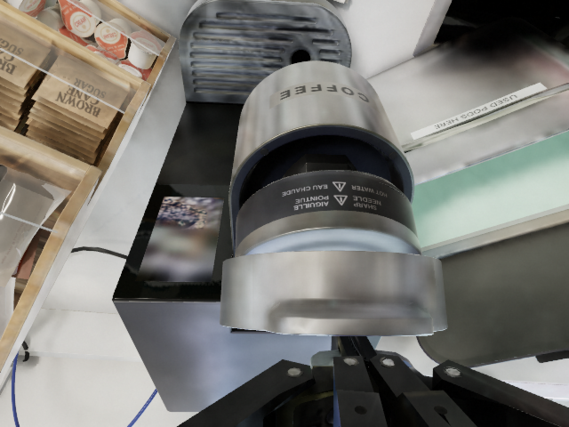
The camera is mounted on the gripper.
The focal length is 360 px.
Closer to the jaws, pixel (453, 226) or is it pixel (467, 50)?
pixel (453, 226)
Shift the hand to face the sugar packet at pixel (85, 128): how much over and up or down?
19.9 centimeters left, then 11.4 centimeters up
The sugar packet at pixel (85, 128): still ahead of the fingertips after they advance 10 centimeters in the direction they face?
yes
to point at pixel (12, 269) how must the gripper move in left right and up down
20.2 centimeters left, then 1.2 centimeters up
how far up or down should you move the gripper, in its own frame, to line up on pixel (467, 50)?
21.4 centimeters up
